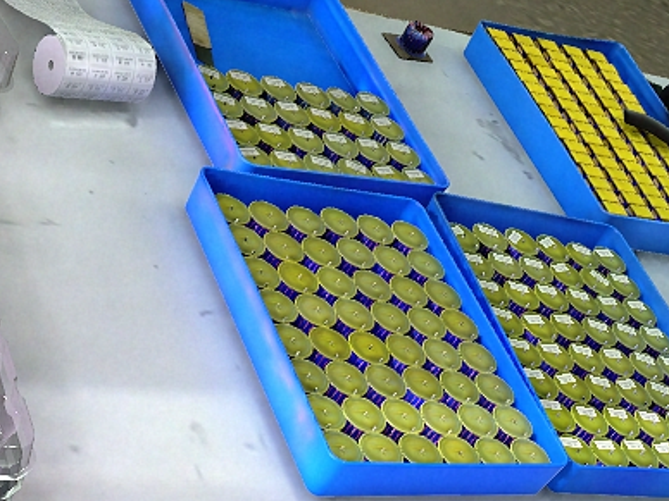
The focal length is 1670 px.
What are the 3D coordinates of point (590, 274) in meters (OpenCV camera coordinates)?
(0.237, 0.022, 1.536)

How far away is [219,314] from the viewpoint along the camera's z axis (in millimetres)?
1278

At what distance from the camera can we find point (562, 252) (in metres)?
1.543

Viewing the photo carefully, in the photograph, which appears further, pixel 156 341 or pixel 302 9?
pixel 302 9

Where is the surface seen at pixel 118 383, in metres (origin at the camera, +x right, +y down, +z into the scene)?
(-0.150, 0.092, 1.165)

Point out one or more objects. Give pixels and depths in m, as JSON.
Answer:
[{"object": "blue tray", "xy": [397, 477], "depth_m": 1.189}, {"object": "white label roll", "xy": [109, 57], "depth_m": 1.383}]

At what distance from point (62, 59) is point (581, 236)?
1.749 ft

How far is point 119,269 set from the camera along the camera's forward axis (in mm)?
1261

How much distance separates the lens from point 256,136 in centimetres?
143.6

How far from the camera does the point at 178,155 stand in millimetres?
1413

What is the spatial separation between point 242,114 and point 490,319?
0.281 metres

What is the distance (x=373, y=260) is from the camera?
4.524 ft

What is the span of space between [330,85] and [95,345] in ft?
1.715

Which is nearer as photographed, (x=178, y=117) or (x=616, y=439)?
(x=616, y=439)

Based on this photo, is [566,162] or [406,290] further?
[566,162]

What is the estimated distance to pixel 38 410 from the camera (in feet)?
3.636

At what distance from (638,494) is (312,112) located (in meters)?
0.451

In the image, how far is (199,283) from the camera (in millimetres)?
1295
